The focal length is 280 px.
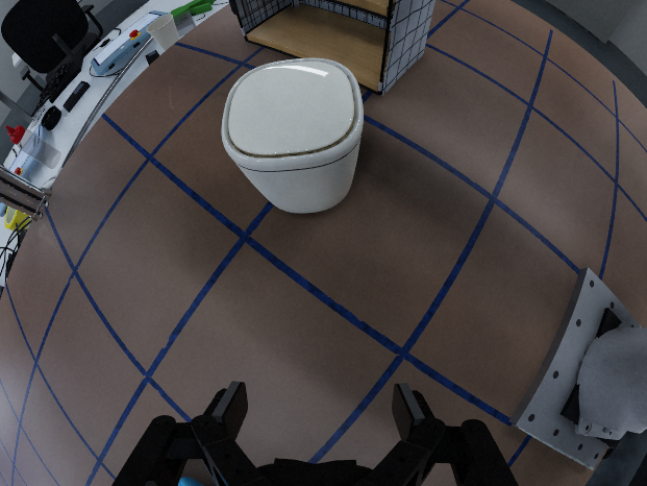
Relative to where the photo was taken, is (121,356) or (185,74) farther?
(185,74)

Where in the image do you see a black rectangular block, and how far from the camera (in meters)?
[80,88], 0.588 meters

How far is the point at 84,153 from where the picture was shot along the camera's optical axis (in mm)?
424

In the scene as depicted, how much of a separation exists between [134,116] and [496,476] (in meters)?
0.655

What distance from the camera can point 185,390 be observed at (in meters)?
0.306

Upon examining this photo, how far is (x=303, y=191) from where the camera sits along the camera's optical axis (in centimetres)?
27.7

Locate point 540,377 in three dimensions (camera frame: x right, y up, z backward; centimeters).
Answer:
(28.4, -17.7, -26.6)

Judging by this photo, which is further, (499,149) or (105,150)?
(105,150)

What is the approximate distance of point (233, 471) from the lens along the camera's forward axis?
0.070 metres

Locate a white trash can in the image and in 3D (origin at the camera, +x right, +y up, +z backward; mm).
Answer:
(276, 135), at (-39, 90, -222)

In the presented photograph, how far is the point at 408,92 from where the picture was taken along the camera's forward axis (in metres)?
0.394

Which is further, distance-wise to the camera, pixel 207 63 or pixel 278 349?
pixel 207 63

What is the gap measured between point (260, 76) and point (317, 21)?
0.323m

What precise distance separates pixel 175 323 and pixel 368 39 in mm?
545

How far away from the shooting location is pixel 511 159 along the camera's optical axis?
1.164 ft

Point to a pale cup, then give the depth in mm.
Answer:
(160, 29), 508 mm

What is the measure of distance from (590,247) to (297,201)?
18.05 inches

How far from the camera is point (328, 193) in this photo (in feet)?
0.964

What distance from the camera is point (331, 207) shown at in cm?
34.7

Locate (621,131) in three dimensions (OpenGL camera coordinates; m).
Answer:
(0.702, 0.259, -0.360)
